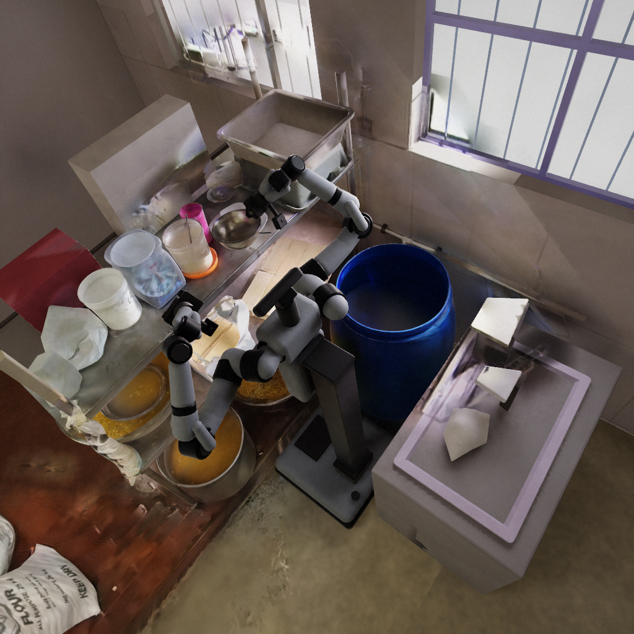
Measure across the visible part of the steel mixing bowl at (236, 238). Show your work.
True size ≈ 14.9 cm
Endpoints: (218, 218), (256, 239)
Size in the image = sqrt((256 - 218)^2 + (239 - 218)^2) = 43 px
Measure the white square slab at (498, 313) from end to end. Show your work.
True size ≈ 13.3 cm
Endpoints: (482, 306), (518, 323)
Size in the image = sqrt((518 - 482)^2 + (323 - 306)^2) = 40 px
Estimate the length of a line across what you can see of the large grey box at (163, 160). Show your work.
True size ≈ 46.8 cm
Endpoints: (97, 206), (201, 135)
Size in the image = sqrt((201 - 97)^2 + (206 - 135)^2) = 126 px
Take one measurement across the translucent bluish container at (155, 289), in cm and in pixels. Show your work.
True size ≈ 25.9 cm
Endpoints: (120, 235), (172, 296)
Size in the image = sqrt((172 - 120)^2 + (296 - 235)^2) = 80 px
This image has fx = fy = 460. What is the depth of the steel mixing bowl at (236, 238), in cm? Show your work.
Depth = focal length * true size / size in the image = 460 * 14.9 / 43 = 159.4 cm
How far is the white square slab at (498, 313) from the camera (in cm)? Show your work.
Depth = focal length * true size / size in the image = 460 * 13.3 / 40 = 152.9 cm
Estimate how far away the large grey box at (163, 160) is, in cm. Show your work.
Depth = focal length * true size / size in the image = 460 * 46.8 / 126 = 170.9 cm
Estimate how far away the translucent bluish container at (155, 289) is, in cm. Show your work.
Depth = focal length * true size / size in the image = 460 * 25.9 / 80 = 148.9 cm
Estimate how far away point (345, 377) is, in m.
1.427
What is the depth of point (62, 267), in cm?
148.8
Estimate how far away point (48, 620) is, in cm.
191.0
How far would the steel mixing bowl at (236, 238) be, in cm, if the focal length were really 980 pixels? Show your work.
Depth = focal length * true size / size in the image = 980 * 14.9 / 43 = 339.6 cm
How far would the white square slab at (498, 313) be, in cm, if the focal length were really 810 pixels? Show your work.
Depth = focal length * true size / size in the image = 810 * 13.3 / 40 = 269.3 cm
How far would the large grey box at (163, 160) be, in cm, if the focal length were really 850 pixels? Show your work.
Depth = focal length * true size / size in the image = 850 * 46.8 / 126 = 315.7 cm
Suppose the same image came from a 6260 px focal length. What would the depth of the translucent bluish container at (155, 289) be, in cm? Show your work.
Depth = focal length * true size / size in the image = 6260 * 25.9 / 80 = 2026.7 cm
